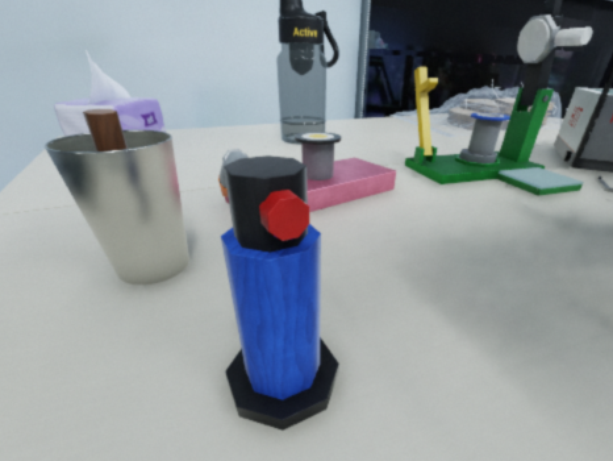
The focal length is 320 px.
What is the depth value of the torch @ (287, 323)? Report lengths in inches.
I'd say 4.1 inches.
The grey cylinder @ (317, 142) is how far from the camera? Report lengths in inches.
Maybe 11.7 inches.
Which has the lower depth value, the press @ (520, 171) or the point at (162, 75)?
Going with the press @ (520, 171).
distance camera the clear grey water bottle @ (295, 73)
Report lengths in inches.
20.7 inches, roughly.
